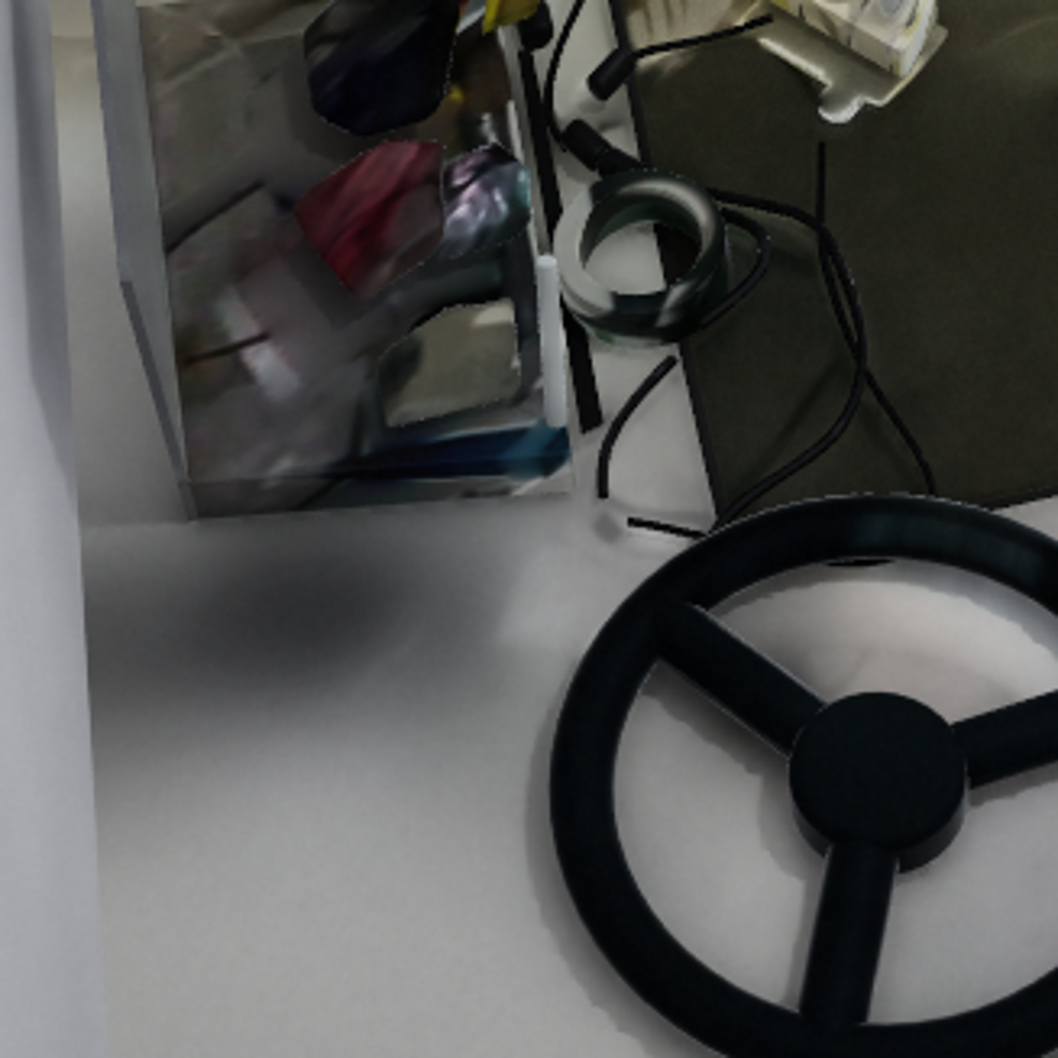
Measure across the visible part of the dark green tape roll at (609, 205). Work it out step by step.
Actual size ≈ 12.3 cm
Opposite edges: (625, 171), (660, 345)
Size in pixels = √((660 − 625)² + (345 − 171)²) = 177 px
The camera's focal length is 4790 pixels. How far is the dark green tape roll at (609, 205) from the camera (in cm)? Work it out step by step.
Depth = focal length × actual size ÷ size in pixels = 4790 × 12.3 ÷ 177 = 332.9 cm
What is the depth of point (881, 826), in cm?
291.6
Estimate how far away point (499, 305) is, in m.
3.157
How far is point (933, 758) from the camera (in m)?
2.936
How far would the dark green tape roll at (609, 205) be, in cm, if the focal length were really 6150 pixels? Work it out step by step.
Depth = focal length × actual size ÷ size in pixels = 6150 × 12.3 ÷ 177 = 427.4 cm
